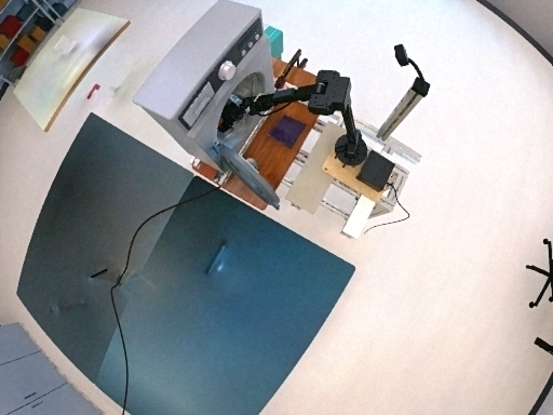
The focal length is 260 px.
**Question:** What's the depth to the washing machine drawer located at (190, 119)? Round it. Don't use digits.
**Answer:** Fifty-five centimetres

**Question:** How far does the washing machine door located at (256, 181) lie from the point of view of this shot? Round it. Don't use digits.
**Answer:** Sixty-three centimetres

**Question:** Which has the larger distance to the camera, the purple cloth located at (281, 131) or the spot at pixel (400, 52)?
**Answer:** The purple cloth located at (281, 131)

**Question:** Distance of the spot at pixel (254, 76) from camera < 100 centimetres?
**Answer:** Yes

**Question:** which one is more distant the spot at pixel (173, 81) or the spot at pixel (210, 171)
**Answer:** The spot at pixel (210, 171)

